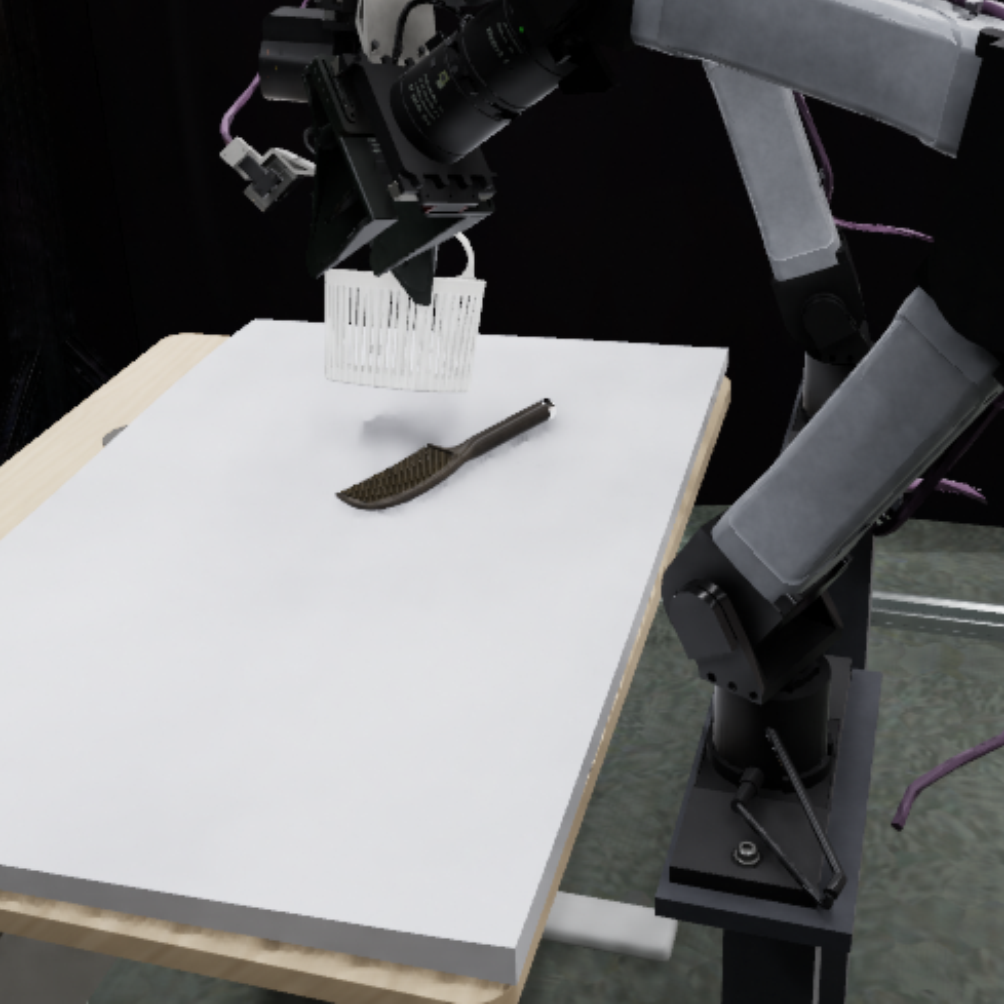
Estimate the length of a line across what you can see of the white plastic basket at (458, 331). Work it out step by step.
Physical size ≈ 13.1 cm
Opposite edges: (324, 312), (479, 312)
Apparent size = 479 - 324 = 155 px
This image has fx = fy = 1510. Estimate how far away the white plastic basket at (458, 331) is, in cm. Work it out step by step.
Distance = focal length × physical size / apparent size = 1510 × 13.1 / 155 = 127.6 cm
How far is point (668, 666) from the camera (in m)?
2.04
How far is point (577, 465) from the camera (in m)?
1.23
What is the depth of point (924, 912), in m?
1.60
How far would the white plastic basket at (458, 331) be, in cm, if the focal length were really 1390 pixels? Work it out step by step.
Distance = focal length × physical size / apparent size = 1390 × 13.1 / 155 = 117.5 cm
